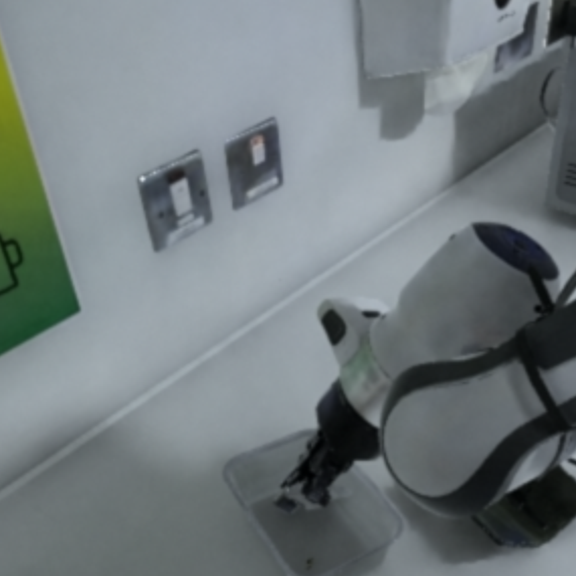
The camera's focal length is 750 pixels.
Depth comparison between the spot at (x=530, y=170) and the spot at (x=534, y=314): which is farther?
The spot at (x=530, y=170).

Is the spot at (x=461, y=249) at less than 0.7m from the camera? Return a boolean.
True

In terms of depth, which comes first from the camera: the spot at (x=449, y=9) or the spot at (x=558, y=382)?
The spot at (x=558, y=382).

For the spot at (x=516, y=17) and the spot at (x=55, y=75), how much farther from the camera is the first (meters)?
0.341m.

